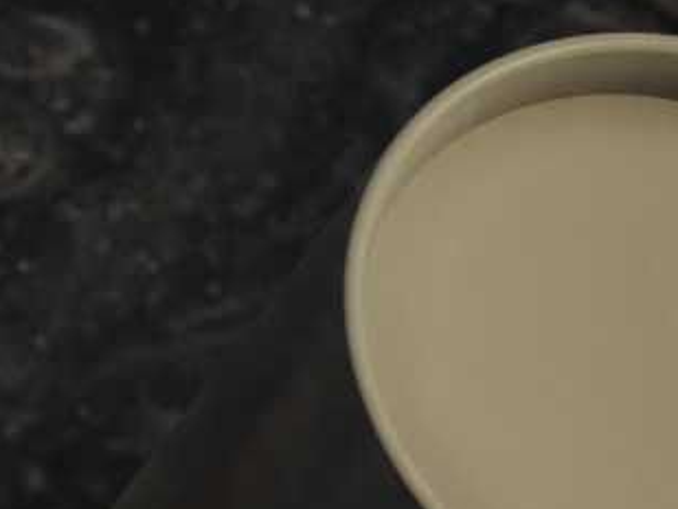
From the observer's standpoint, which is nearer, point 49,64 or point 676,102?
point 676,102

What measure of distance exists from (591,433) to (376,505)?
21 millimetres

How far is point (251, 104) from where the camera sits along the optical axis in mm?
542

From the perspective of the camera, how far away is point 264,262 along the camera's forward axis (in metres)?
0.531

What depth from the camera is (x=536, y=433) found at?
36.4cm

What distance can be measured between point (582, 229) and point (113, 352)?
6.00 inches

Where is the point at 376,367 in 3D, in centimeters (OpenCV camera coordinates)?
(0.3, 0.9, 36.4)

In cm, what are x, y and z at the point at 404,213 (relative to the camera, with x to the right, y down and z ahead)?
(0.5, -0.3, 37.1)

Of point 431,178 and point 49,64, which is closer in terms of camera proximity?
point 431,178

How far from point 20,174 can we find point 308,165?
0.115 ft

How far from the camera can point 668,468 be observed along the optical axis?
0.366m

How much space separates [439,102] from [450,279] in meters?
0.014

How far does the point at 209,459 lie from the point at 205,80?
0.161 m

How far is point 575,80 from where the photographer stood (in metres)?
0.380

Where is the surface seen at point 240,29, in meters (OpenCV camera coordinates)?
(-0.012, -0.027, 0.547)

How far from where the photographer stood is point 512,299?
1.214 ft

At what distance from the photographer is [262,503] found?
37.2 centimetres

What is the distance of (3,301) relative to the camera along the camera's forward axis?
1.705ft

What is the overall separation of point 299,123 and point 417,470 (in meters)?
0.186

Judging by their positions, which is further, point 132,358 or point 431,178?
point 132,358

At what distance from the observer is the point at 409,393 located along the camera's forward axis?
1.192ft
